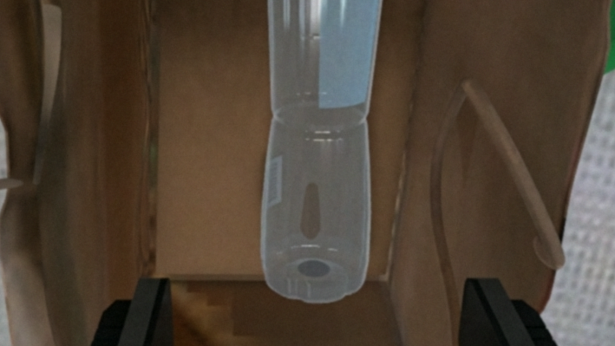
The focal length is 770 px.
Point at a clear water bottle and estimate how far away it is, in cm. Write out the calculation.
Pixel: (326, 35)
Edges: (271, 101), (369, 103)
Apparent size = √((369 - 271)² + (103 - 101)²) = 98 px
True size ≈ 5.2 cm
Depth = focal length × true size / apparent size = 770 × 5.2 / 98 = 40.9 cm
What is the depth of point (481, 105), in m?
0.188
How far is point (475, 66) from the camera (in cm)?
33.4
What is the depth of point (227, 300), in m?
0.483
